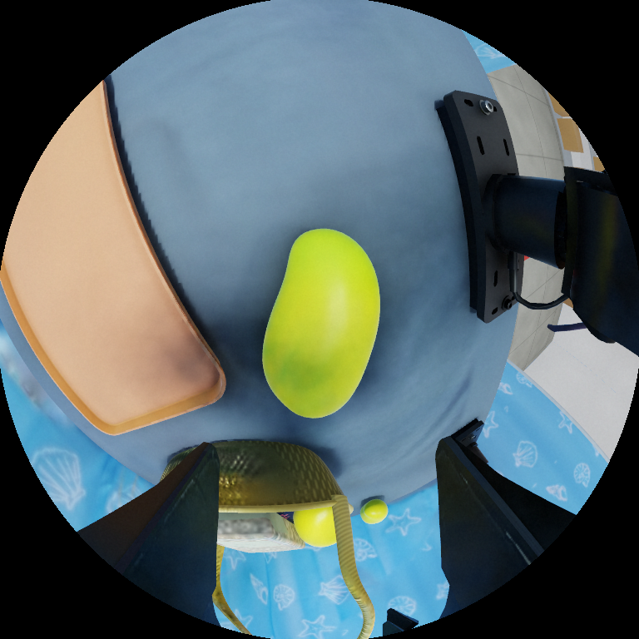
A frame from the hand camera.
the yellow mango @ [324, 281] depth (centimetres): 10
distance between the yellow wicker basket @ [287, 485] and the yellow mango @ [324, 281] (centimetres): 18
farther from camera (point [330, 175] vs the yellow wicker basket @ [287, 485]): yellow wicker basket @ [287, 485]
